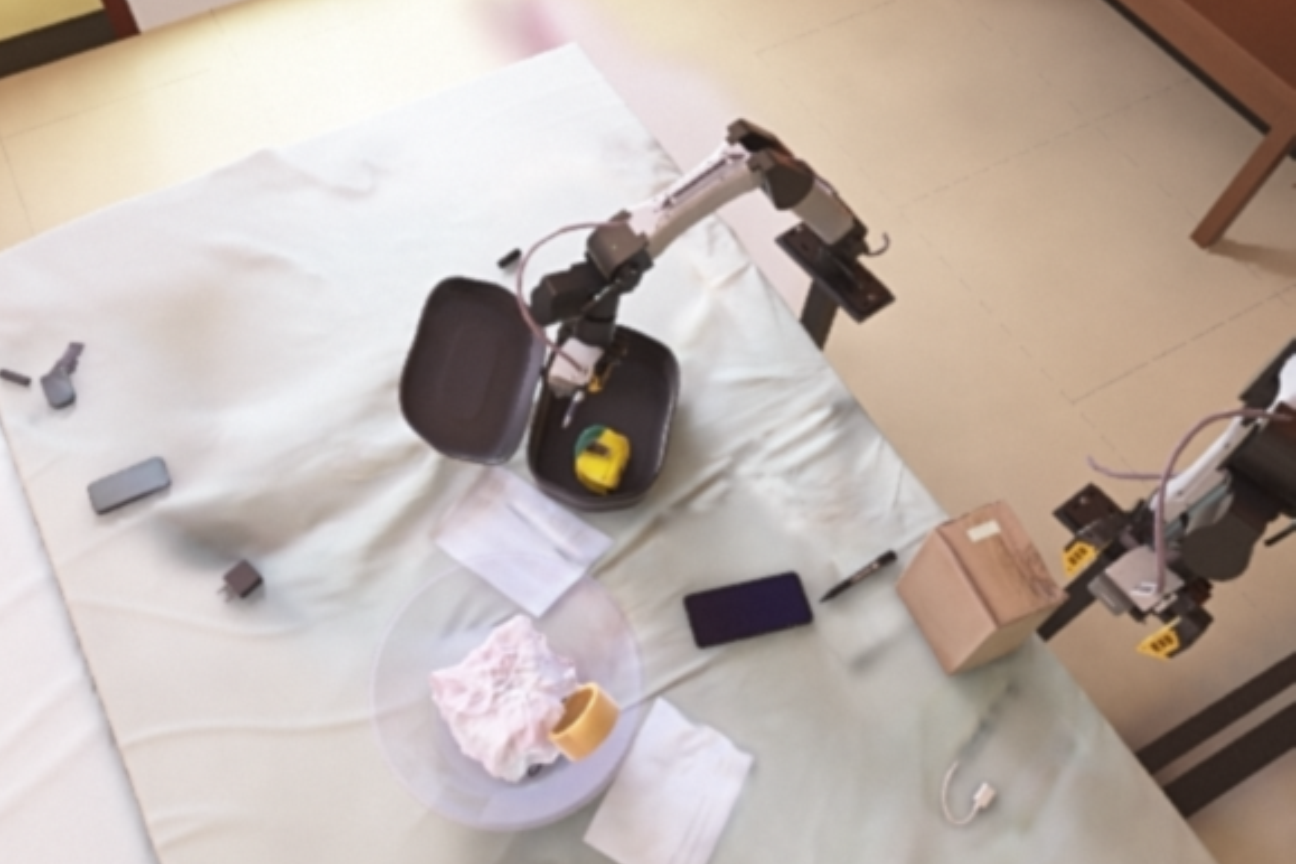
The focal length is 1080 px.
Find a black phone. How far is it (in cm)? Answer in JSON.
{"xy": [762, 618], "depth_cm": 148.2}
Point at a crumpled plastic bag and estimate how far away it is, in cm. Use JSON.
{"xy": [506, 719], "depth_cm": 132.7}
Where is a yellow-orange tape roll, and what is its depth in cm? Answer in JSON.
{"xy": [576, 742], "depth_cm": 129.8}
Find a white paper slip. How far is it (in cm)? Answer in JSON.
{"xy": [654, 809], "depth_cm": 135.8}
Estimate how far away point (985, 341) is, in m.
2.334
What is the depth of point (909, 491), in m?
1.598
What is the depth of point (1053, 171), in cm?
259.7
